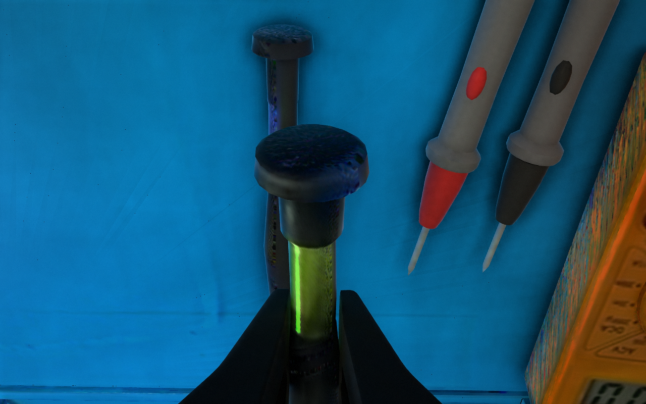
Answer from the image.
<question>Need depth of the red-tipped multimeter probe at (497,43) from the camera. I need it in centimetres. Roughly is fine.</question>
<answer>approx. 12 cm</answer>
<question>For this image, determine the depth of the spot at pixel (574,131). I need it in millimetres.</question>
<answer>approx. 148 mm</answer>
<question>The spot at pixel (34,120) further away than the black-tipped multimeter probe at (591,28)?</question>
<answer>yes</answer>
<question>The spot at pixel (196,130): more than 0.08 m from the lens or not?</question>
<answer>yes</answer>
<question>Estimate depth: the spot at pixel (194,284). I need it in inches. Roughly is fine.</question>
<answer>approx. 7 in</answer>
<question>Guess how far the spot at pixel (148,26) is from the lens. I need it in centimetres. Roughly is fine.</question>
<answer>approx. 13 cm</answer>
